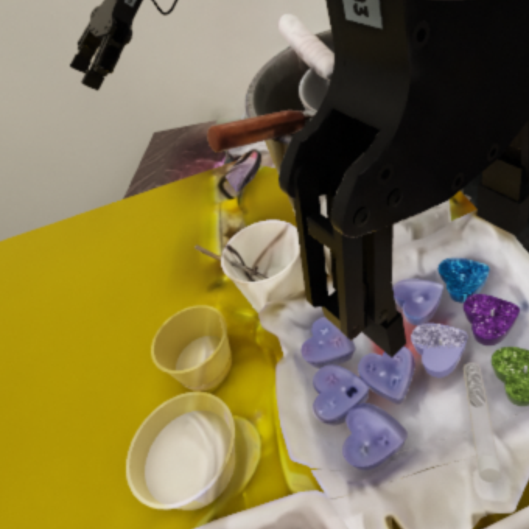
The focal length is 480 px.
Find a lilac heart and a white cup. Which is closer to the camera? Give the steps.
Lilac heart: at (388, 381), depth ≈ 31.3 cm
White cup: at (266, 243), depth ≈ 40.3 cm
Compare the depths: 31.3 < 40.3
Closer to the camera: lilac heart
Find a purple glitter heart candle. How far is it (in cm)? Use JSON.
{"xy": [483, 319], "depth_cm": 33.2}
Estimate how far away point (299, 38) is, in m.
0.39
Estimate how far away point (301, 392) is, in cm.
31.9
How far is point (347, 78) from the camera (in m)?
0.11
